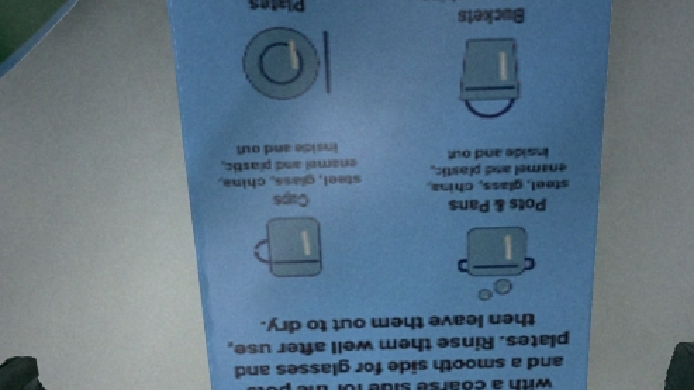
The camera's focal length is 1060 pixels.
What's the distance from my viewpoint to the spot at pixel (507, 316), in mm?
190
I need to know: is the spot at pixel (458, 313) nearer the camera than the spot at pixel (82, 10) is?
yep
The spot at pixel (218, 162) and the spot at pixel (13, 290): which is further from the camera?
spot at pixel (13, 290)
Please tell me the depth of the spot at pixel (90, 221) as seen from the camera. (in mm)
256
Camera-to-spot at pixel (577, 238) range, in mm?
183
